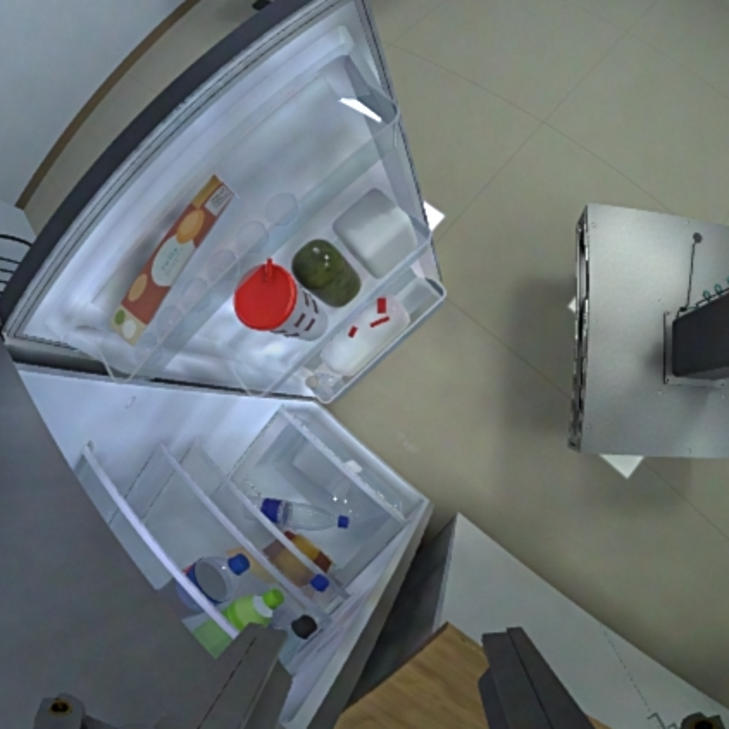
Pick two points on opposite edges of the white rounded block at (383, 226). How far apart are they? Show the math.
Actual size ~ 10.7 cm
Opposite edges: (351, 254), (402, 210)
Size in the image = sqrt((402 - 351)**2 + (254 - 210)**2) = 67 px
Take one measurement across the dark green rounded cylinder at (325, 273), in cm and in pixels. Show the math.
Actual size ~ 7.2 cm
Opposite edges: (308, 291), (342, 257)
Size in the image = sqrt((342 - 308)**2 + (291 - 257)**2) = 48 px
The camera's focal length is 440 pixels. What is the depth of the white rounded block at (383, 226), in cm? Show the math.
Distance = focal length * actual size / size in the image = 440 * 10.7 / 67 = 70.3 cm
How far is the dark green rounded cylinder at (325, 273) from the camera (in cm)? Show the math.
Distance = focal length * actual size / size in the image = 440 * 7.2 / 48 = 66.0 cm
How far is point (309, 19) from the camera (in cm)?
33.4
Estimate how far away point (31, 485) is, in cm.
21.8
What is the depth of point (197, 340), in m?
0.671
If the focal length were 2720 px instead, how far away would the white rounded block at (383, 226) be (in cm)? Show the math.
Distance = focal length * actual size / size in the image = 2720 * 10.7 / 67 = 434.4 cm
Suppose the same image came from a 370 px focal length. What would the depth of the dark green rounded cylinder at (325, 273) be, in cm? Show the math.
Distance = focal length * actual size / size in the image = 370 * 7.2 / 48 = 55.5 cm
